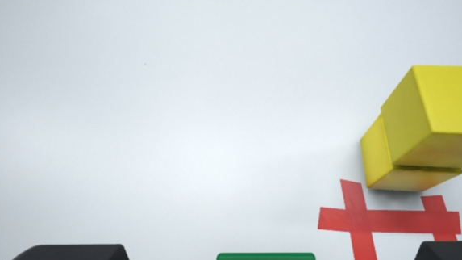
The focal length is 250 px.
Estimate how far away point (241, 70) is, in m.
0.288
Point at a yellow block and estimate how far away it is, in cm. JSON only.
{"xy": [422, 115], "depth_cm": 14.3}
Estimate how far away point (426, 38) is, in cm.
30.2
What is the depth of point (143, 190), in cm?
22.5
